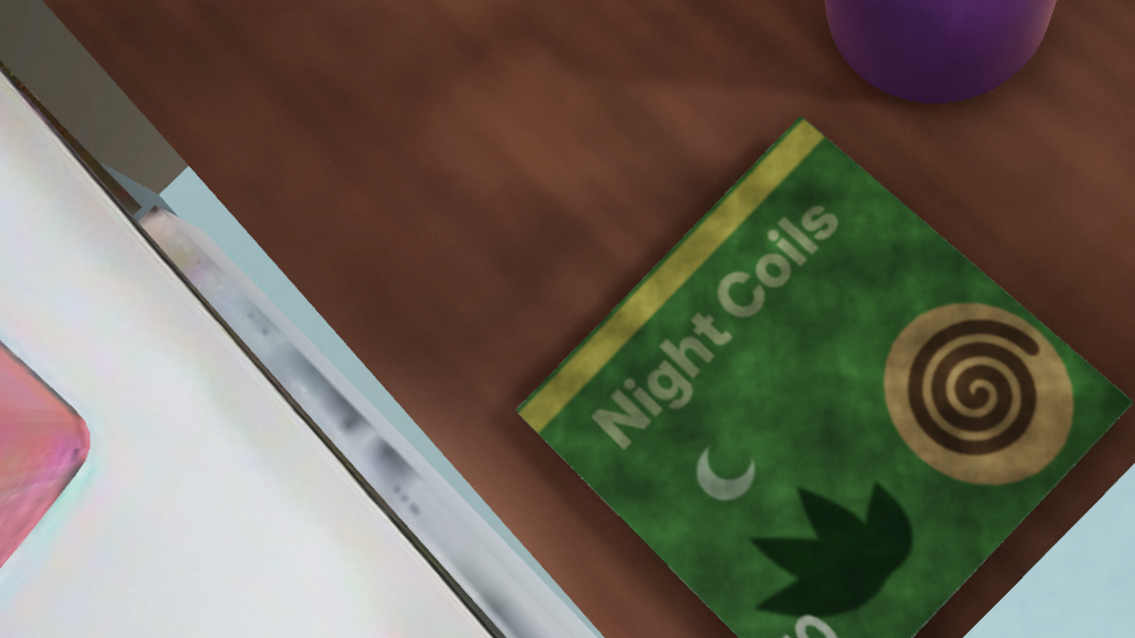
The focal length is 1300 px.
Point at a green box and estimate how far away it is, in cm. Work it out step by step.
Position in the image: (778, 432)
Edges: (660, 261), (980, 565)
Size in the image = √((980 − 660)² + (565 − 261)²) = 441 px
Physical size ≈ 13.9 cm
Distance from the camera = focal length × physical size / size in the image = 1300 × 13.9 / 441 = 41.0 cm
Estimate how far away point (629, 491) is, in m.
0.415
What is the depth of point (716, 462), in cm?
41.3
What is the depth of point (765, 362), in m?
0.417
